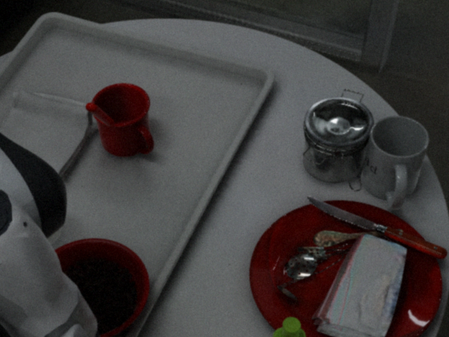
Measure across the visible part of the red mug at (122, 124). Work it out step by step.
Real span ≈ 11.3 cm
Opposite edges: (119, 83), (126, 156)
Span in pixels = √((126 - 119)² + (156 - 83)²) = 73 px
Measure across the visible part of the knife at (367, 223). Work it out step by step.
Real span ≈ 20.7 cm
Opposite edges: (308, 200), (446, 255)
Span in pixels = √((446 - 308)² + (255 - 200)²) = 149 px
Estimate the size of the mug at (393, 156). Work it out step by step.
Real span ≈ 12.5 cm
Opposite edges: (381, 199), (405, 116)
Span in pixels = √((405 - 381)² + (199 - 116)²) = 86 px
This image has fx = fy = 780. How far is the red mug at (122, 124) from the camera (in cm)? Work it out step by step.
Depth = focal length × real span / span in pixels = 780 × 11.3 / 73 = 120.7 cm
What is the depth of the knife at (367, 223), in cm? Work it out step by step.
Depth = focal length × real span / span in pixels = 780 × 20.7 / 149 = 108.4 cm
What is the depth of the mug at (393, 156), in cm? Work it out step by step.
Depth = focal length × real span / span in pixels = 780 × 12.5 / 86 = 113.4 cm
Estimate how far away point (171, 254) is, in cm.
110.3
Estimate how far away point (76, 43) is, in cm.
140.6
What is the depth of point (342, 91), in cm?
129.8
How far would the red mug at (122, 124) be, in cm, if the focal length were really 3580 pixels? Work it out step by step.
Depth = focal length × real span / span in pixels = 3580 × 11.3 / 73 = 554.2 cm
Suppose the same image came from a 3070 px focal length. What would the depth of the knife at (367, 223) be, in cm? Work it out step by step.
Depth = focal length × real span / span in pixels = 3070 × 20.7 / 149 = 426.5 cm
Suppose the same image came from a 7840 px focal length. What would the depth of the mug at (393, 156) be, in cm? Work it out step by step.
Depth = focal length × real span / span in pixels = 7840 × 12.5 / 86 = 1139.5 cm
